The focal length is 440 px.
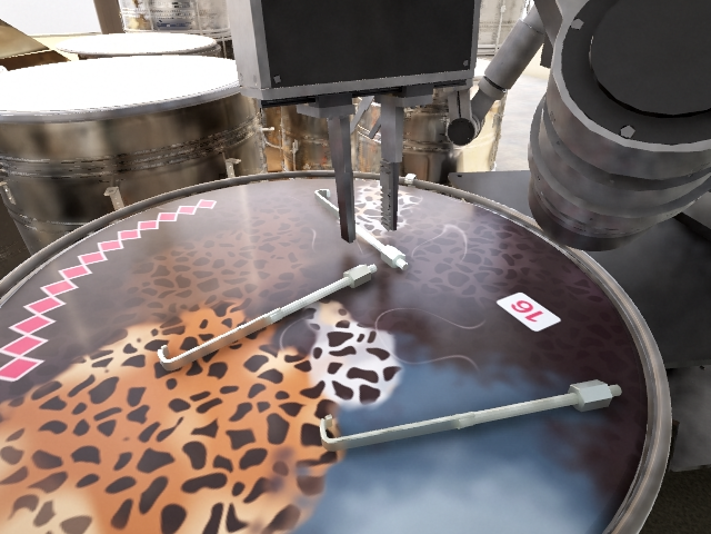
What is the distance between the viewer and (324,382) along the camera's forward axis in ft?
0.752

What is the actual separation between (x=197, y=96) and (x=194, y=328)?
1.587 feet

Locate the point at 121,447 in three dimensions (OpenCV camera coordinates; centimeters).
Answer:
(-10.4, 8.0, 19.5)

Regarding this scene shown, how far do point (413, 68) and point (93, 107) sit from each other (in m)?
0.502

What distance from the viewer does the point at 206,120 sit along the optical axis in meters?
0.665

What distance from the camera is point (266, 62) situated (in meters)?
0.241

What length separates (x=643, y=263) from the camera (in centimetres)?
56.6

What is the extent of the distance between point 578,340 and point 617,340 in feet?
0.076

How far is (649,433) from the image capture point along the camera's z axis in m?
0.212

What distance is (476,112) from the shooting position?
95.4 cm

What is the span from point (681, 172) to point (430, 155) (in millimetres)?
1026

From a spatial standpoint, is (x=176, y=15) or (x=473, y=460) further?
(x=176, y=15)

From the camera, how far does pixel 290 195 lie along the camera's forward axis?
1.404 feet

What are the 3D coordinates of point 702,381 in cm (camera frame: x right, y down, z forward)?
(50.6, 16.6, 64.3)

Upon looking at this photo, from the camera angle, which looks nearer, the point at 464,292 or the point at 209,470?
the point at 209,470

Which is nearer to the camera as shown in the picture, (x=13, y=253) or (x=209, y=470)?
(x=209, y=470)

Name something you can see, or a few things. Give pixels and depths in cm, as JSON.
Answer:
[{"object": "white rod", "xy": [394, 259], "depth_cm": 31.8}]

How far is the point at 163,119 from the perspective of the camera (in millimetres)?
621
